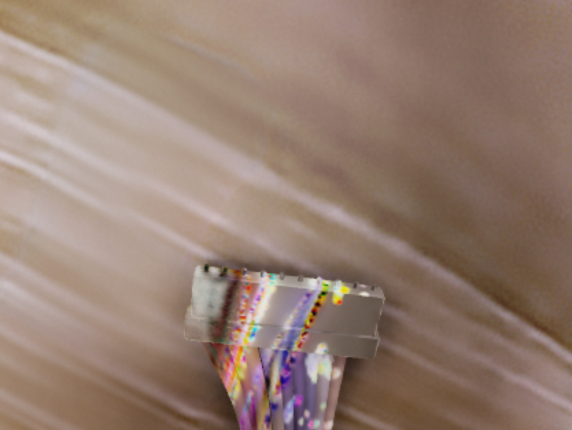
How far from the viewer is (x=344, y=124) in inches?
3.45

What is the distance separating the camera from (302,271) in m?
0.092

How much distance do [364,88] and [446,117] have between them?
0.013 metres

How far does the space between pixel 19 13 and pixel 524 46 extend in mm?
77

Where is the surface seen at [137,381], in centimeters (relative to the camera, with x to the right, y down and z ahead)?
(-2.5, 2.8, 9.6)

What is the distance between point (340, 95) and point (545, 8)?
35 mm

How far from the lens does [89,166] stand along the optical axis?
8.9 cm

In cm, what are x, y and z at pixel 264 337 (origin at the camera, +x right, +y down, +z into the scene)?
(-0.3, 1.8, 8.9)

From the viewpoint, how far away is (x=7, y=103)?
0.286 ft

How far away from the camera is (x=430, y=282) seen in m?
0.092

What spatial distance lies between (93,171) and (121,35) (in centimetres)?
2.1

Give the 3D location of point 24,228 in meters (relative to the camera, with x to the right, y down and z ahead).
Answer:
(-0.042, 0.001, 0.091)

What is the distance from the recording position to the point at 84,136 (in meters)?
0.088

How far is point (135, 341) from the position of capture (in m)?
0.095

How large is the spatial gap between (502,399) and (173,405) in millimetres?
58

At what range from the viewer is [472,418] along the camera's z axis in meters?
0.097

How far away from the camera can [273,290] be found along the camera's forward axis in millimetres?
86
